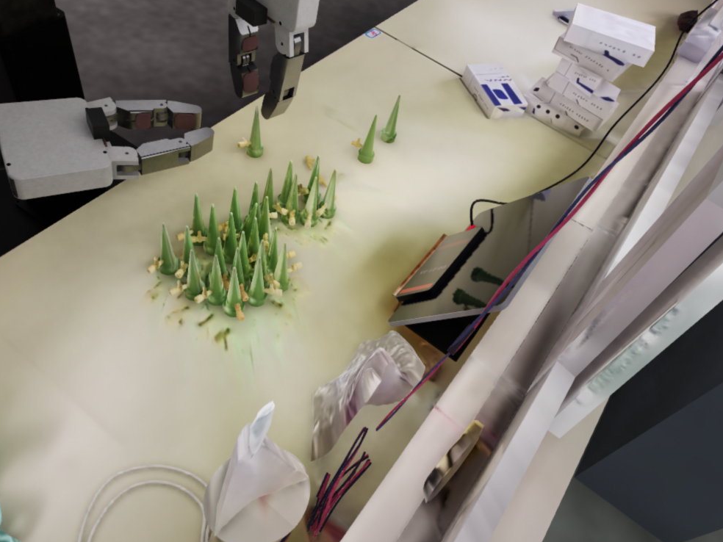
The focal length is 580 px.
Along the viewing direction, how far away is the clear plastic bag at [380, 371]? In millimeters, please. Just the number.
Answer:
653
what is distance between the clear plastic bag at [380, 371] and the spot at [204, 529]
In millimeters, please. Just the number.
Answer:
264
Determine whether the spot at [691, 329] is located at a distance greater than 4000 millimeters from the camera. (Y/N)
Answer:
N
Which one is less deep in the scene, the spot at [206, 0] or the spot at [411, 383]?
Answer:
spot at [411, 383]
In terms of distance from the camera, does the spot at [708, 39] exceed the spot at [249, 488]? (Y/N)
Answer:
Y
